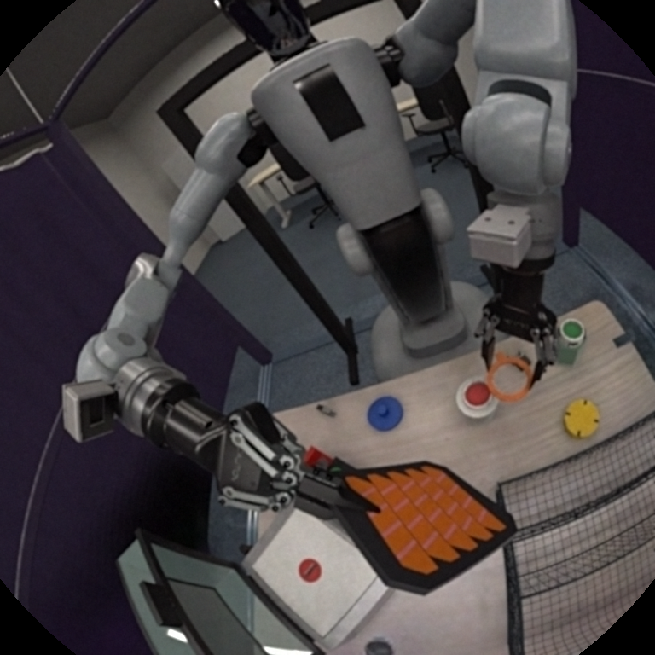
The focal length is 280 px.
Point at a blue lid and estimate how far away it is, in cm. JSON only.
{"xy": [378, 415], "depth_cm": 51.0}
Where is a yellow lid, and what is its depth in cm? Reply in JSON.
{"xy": [575, 425], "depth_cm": 29.7}
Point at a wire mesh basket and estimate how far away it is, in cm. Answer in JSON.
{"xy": [508, 591], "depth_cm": 19.0}
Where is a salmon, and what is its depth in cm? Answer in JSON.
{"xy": [411, 538], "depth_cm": 14.3}
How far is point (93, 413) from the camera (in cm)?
18.3
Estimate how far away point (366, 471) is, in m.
0.221
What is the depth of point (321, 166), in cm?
46.3
